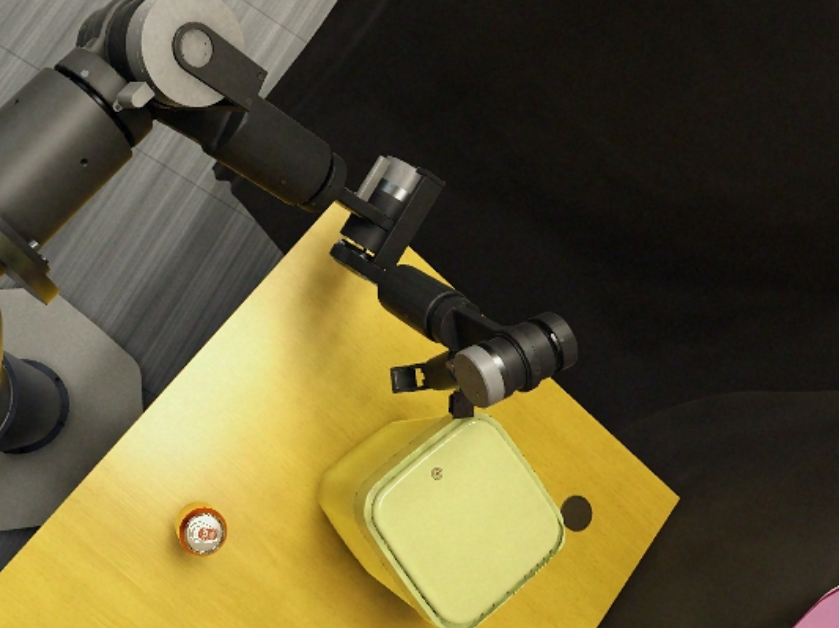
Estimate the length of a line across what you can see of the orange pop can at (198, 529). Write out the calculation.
True span ≈ 6.3 cm
Endpoints: (179, 539), (223, 517)
Span in the image = √((223 − 179)² + (539 − 517)²) = 49 px
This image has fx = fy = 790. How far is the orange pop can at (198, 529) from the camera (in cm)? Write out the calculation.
Distance = focal length × true span / span in the image = 790 × 6.3 / 49 = 101.6 cm
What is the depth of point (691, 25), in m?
0.913
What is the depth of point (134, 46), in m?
0.632
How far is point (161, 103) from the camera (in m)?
0.674
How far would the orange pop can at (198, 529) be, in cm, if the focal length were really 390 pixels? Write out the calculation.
Distance = focal length × true span / span in the image = 390 × 6.3 / 49 = 50.1 cm
